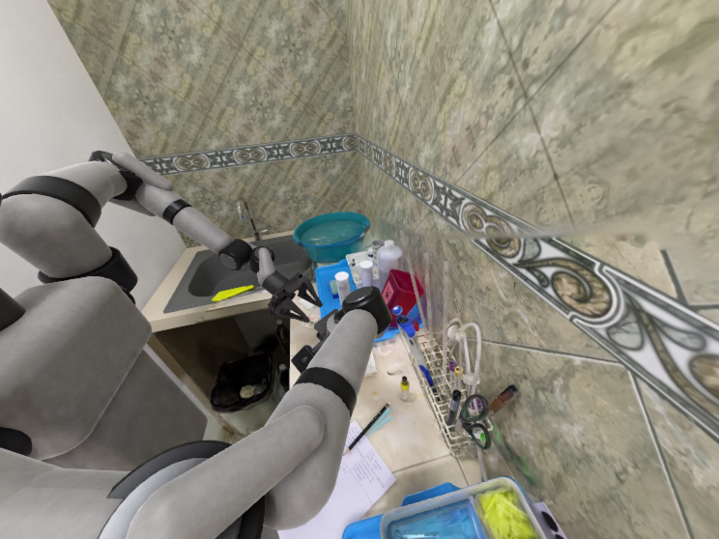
- Please tell me the depth of the point at 615,161 as seen from the camera.
1. 8.5 inches 2. 25.1 inches 3. 14.6 inches 4. 43.1 inches
- 1
- I'd like the distance from the camera to the micropipette at 410,341.
1. 19.1 inches 2. 35.2 inches
- 1
- What is the depth value of the teal plastic basin at 344,238?
1. 91.2 inches 2. 44.3 inches 3. 21.5 inches 4. 187.8 inches
- 2
